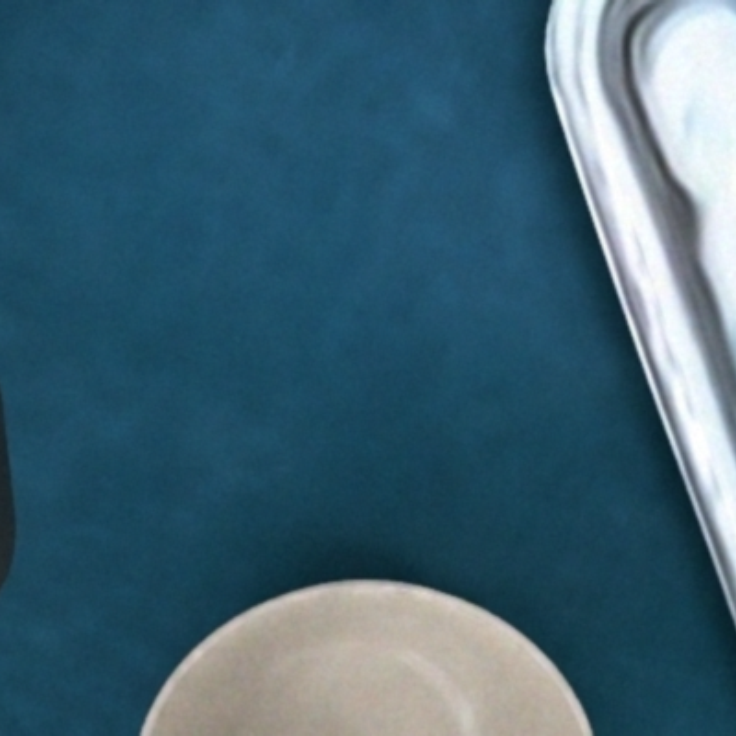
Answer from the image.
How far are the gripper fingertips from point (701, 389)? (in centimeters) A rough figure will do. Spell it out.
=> Twenty centimetres
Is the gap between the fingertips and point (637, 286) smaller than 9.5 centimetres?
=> No
